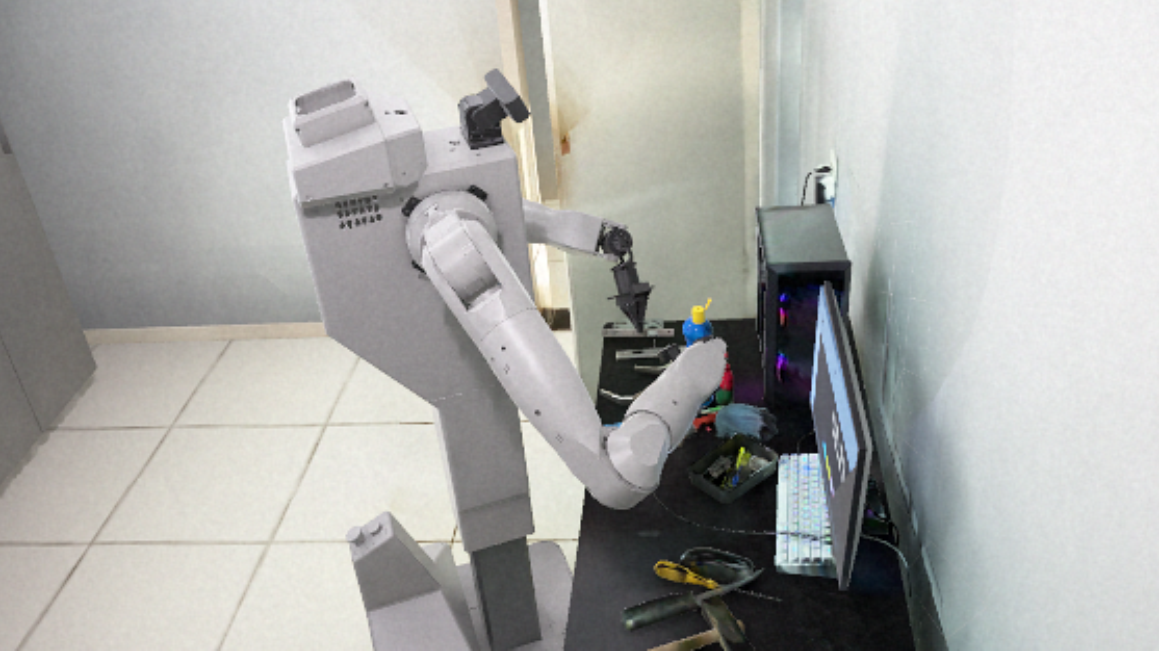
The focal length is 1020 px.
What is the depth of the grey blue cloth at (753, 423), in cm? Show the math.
True span: about 13.1 cm
Edges: (715, 419), (775, 426)
Apparent span = sqrt((775 - 715)^2 + (426 - 419)^2) = 60 px
Depth = focal length * true span / apparent span = 1020 * 13.1 / 60 = 222.7 cm
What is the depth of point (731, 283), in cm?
372.6
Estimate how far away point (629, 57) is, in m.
3.037
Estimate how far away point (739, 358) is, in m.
2.442
